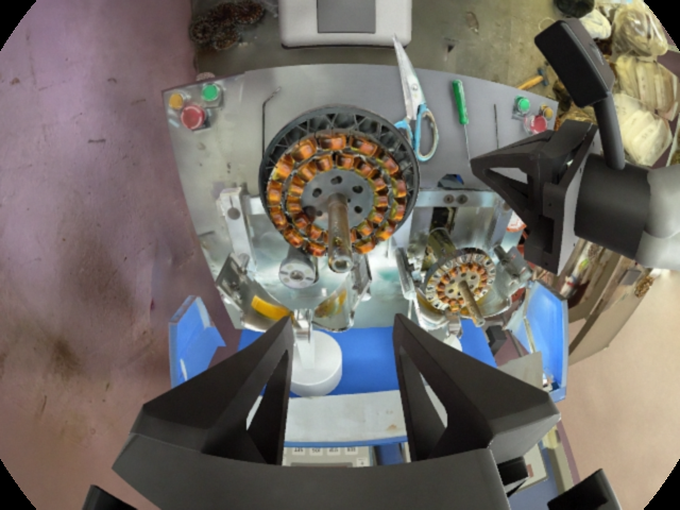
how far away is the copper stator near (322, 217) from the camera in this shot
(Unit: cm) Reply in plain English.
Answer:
Depth: 25.8 centimeters.
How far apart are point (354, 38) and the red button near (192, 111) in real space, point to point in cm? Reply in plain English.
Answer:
Looks like 73.0 centimeters.
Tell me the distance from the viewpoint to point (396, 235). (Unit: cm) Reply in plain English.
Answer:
44.6 centimeters.
